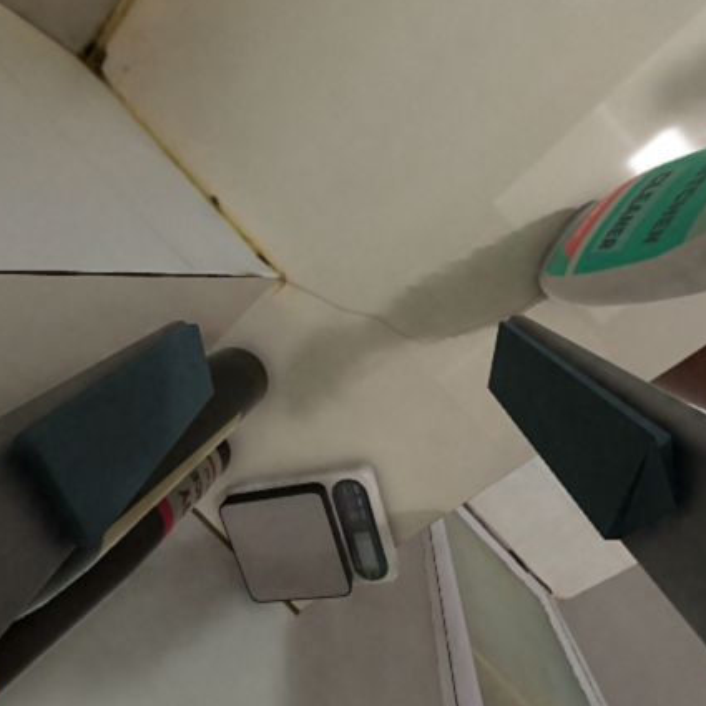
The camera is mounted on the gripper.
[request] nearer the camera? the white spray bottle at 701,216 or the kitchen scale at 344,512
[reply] The white spray bottle.
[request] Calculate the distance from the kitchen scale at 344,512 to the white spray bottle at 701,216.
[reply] 332 millimetres.
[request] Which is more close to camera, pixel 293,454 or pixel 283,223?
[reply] Pixel 283,223.
